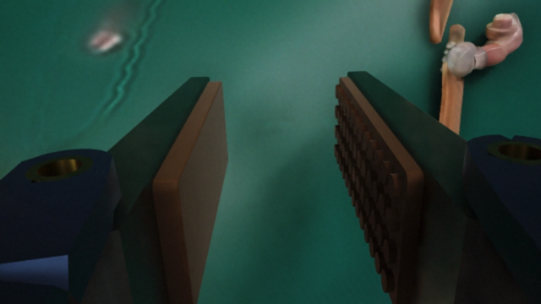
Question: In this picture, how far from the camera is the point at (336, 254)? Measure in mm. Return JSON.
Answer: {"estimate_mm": 132}

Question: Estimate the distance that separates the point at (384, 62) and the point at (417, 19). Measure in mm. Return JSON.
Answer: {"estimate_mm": 18}

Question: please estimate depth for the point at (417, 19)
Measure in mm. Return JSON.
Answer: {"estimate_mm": 138}

